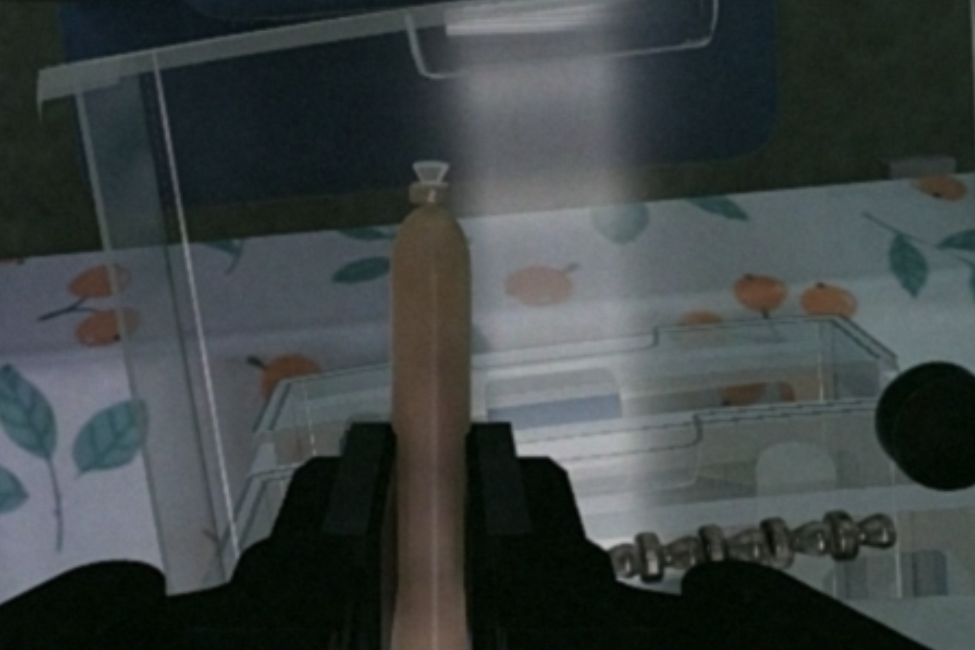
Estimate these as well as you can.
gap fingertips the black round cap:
16.6 centimetres
